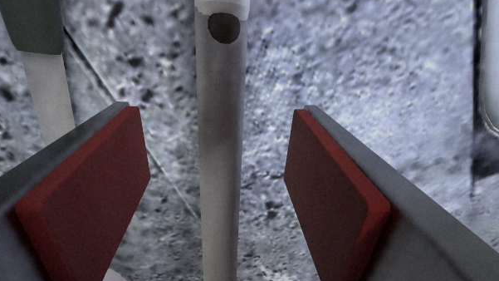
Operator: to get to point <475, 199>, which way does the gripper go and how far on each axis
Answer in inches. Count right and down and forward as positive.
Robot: +6.7, +2.9, +2.4
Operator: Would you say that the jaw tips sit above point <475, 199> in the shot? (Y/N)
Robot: Y
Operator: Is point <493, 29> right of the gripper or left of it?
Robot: right
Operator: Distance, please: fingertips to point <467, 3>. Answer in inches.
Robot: 5.3
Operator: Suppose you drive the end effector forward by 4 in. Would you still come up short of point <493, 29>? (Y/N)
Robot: N
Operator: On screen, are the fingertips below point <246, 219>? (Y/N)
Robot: N
